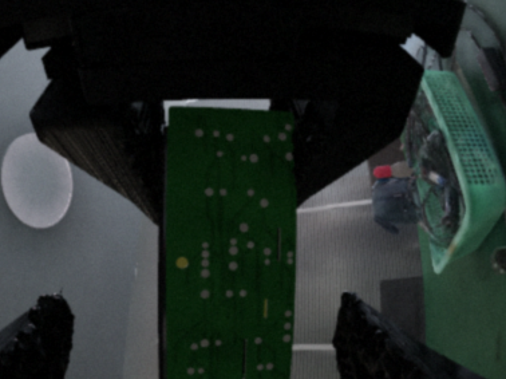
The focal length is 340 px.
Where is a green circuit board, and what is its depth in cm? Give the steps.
Pixel: (228, 212)
Opposite edges: (165, 257), (295, 257)
Span in pixels = 295 − 165 = 130 px
Real span ≈ 3.6 cm
Depth = focal length × real span / span in pixels = 340 × 3.6 / 130 = 9.4 cm
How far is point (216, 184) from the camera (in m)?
0.091
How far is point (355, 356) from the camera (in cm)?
8.3
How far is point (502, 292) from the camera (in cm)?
43.3
